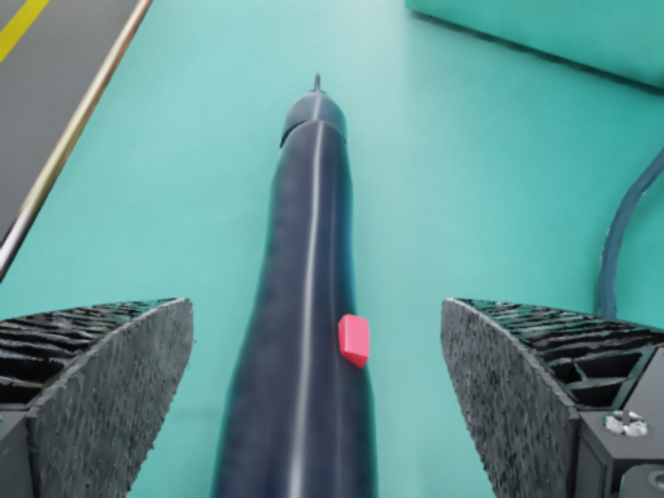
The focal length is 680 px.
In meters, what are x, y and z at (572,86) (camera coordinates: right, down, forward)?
(0.117, -0.079, 0.329)

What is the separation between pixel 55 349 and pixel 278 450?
70 millimetres

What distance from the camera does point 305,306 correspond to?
0.605 ft

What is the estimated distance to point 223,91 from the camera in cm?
32.8

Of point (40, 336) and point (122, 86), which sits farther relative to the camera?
point (122, 86)

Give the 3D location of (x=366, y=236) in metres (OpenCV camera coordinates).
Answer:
(0.013, -0.005, 0.258)

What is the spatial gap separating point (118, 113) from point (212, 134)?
0.05 meters

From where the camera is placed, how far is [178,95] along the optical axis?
0.33 metres

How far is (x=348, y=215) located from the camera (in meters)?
0.23

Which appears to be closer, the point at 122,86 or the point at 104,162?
the point at 104,162

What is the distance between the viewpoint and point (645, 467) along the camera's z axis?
0.06m

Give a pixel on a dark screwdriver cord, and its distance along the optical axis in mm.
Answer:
(630, 202), 244 mm

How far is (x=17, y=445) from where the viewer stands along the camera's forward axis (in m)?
0.07

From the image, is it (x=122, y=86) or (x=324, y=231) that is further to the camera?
(x=122, y=86)

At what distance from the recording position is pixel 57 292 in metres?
0.24

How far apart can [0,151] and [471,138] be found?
54.15 inches

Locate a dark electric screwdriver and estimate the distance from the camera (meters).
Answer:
[324, 383], 0.164 meters

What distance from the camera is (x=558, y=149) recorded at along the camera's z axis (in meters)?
0.29

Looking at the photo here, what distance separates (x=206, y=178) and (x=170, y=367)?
0.17 metres
